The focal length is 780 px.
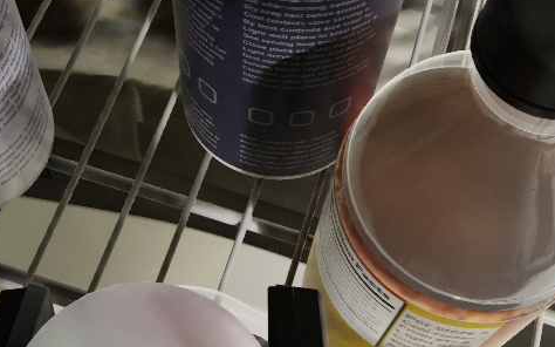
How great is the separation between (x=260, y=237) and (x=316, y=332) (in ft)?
3.329

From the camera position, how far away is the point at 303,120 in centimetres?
29.1

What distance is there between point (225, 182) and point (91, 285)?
65.4 centimetres

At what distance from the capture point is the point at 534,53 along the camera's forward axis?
141 millimetres

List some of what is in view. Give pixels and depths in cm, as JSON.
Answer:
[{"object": "dark blue canister", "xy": [297, 99], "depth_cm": 27.6}]

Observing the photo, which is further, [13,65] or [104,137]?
[104,137]

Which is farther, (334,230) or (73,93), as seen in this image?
(73,93)

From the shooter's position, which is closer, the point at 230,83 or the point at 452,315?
the point at 452,315

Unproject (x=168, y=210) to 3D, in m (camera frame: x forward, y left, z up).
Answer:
(1.124, 0.158, -0.053)

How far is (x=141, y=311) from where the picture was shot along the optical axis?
0.287 feet

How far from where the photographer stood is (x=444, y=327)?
0.660ft

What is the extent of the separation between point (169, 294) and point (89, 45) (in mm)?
715

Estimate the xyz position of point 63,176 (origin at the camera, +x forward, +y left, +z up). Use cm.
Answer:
(113.0, 31.1, -0.4)

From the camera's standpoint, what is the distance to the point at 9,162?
0.300 m

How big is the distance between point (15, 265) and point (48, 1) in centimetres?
22.1

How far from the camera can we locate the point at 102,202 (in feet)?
3.862

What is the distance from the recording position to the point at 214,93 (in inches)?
11.36

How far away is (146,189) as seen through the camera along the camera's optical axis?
336 millimetres
